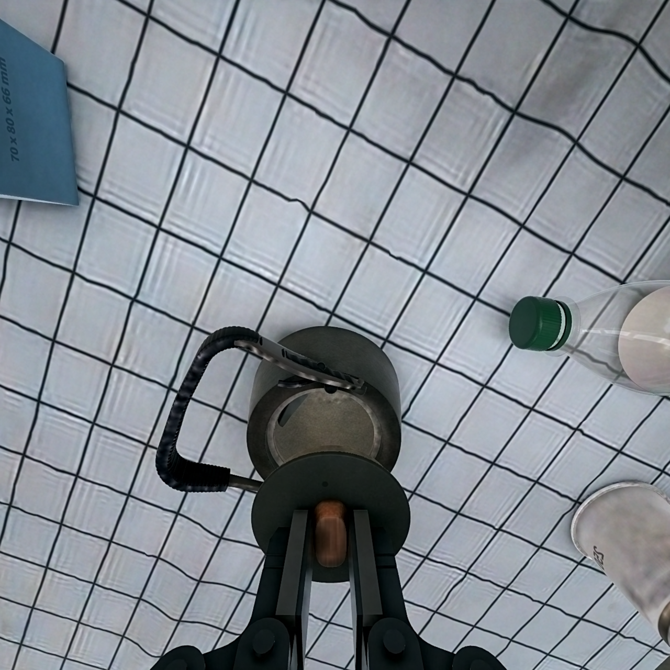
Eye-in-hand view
How far ahead of your fingertips is the black kettle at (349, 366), counting only the way the gripper faces (cm)?
Answer: 6.5 cm
Alignment to the black kettle, two components please: lateral and vertical. I need it in cm.
Answer: right: 0.9 cm, then up: 4.3 cm
